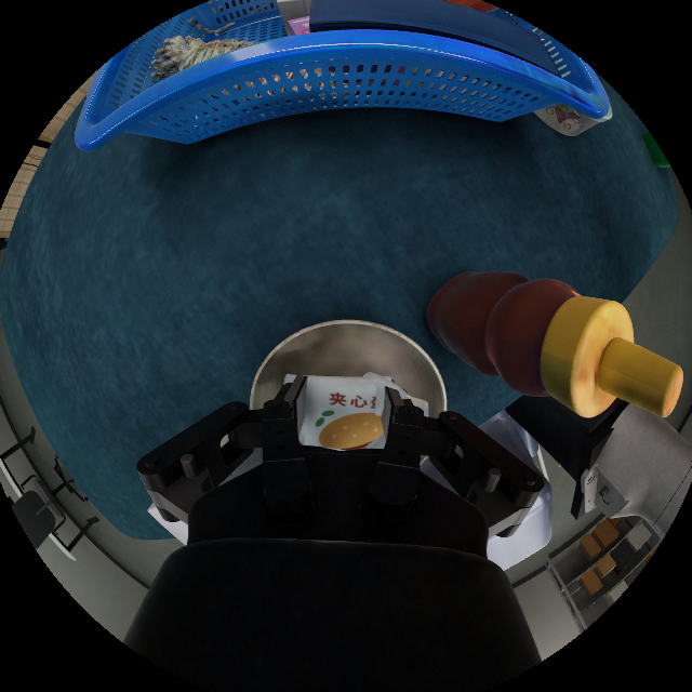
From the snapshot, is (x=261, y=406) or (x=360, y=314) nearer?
(x=261, y=406)

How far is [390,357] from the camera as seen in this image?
0.578 ft

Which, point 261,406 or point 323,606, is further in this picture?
point 261,406

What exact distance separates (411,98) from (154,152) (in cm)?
23.2

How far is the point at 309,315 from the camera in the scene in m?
0.184

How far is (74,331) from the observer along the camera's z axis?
0.622ft

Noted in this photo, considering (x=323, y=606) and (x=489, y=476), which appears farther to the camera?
(x=489, y=476)

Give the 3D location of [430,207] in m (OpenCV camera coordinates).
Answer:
(0.063, -0.103, 0.163)

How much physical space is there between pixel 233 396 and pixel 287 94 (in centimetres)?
23.2

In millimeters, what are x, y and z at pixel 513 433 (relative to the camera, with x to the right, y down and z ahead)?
(282, 147, 351)

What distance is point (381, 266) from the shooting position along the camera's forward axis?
0.574 ft

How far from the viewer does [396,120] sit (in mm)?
144

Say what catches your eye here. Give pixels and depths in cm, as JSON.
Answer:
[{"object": "dark bottle", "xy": [463, 314], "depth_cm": 12.2}, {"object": "blue basket", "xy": [157, 127], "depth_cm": 8.9}]

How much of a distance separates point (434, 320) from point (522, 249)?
0.358 ft

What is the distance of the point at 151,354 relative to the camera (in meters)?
0.194

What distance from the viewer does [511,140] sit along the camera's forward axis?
0.463 ft

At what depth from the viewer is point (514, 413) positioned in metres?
0.475
